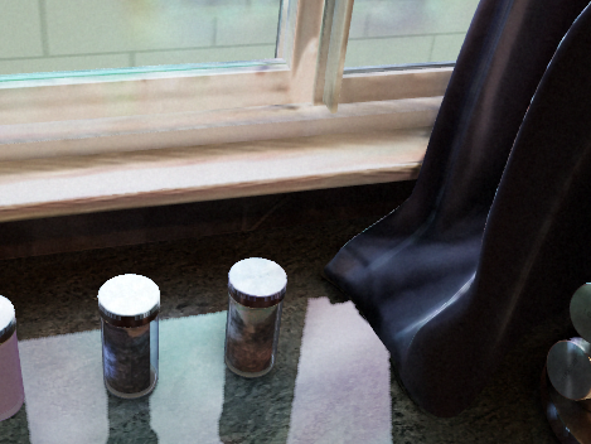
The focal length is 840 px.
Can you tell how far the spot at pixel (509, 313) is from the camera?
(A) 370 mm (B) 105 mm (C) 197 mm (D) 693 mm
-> (D) 693 mm
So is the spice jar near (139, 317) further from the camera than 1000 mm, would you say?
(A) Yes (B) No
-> (B) No
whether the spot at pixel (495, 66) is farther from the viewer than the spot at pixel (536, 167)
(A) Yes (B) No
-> (A) Yes
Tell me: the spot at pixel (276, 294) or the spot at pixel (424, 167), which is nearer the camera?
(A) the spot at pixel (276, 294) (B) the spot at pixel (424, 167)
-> (A) the spot at pixel (276, 294)
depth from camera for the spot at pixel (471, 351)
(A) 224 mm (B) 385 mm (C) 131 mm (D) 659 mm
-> (D) 659 mm
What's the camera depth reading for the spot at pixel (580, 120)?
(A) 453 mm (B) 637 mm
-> (B) 637 mm
